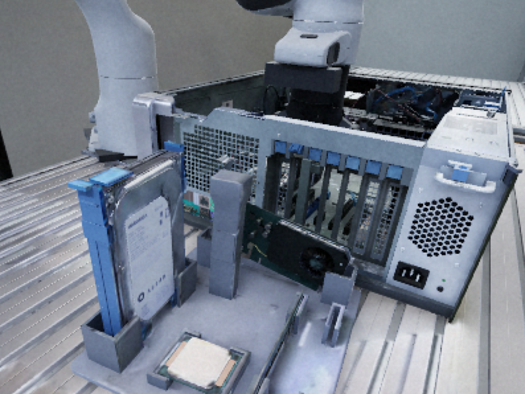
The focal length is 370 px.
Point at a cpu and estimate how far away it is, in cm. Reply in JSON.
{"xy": [197, 370], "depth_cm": 30.0}
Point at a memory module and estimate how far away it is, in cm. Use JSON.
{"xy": [287, 332], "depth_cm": 33.2}
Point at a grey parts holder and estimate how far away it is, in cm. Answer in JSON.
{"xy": [318, 343], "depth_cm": 34.7}
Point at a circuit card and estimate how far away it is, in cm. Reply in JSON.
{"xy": [300, 258], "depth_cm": 39.9}
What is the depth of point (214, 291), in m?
0.399
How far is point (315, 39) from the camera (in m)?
0.434
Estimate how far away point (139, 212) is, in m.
0.288
